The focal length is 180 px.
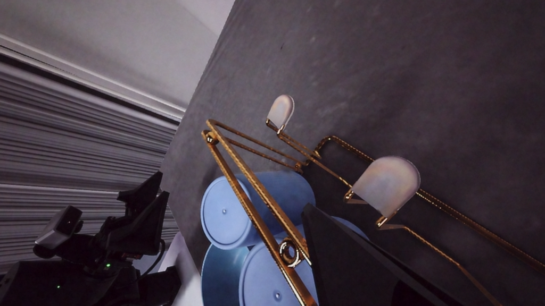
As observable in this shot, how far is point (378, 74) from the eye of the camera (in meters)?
0.24

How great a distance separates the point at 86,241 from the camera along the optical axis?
0.894ft

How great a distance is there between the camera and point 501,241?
0.14 meters

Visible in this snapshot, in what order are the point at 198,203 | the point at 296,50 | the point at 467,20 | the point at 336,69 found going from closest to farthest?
the point at 467,20, the point at 336,69, the point at 296,50, the point at 198,203

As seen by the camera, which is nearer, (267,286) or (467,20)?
(267,286)

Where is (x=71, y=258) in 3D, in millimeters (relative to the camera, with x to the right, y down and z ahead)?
(-278, 146, 246)

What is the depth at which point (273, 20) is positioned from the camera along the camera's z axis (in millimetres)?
432

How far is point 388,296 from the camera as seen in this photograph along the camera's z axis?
0.041 ft

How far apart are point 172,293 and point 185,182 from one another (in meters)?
0.25

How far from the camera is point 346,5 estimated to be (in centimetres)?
30.3

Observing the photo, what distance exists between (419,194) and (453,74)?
135 millimetres

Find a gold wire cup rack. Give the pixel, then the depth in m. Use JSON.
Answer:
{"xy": [391, 194], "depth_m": 0.078}

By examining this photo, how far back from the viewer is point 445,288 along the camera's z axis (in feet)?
0.51

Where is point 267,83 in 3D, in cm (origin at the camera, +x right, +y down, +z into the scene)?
(-1.0, -15.0, 38.3)

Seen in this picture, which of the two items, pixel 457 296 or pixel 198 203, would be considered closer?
pixel 457 296

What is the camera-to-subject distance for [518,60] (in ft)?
0.54

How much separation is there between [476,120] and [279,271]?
22.6cm

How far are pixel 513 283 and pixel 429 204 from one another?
0.07m
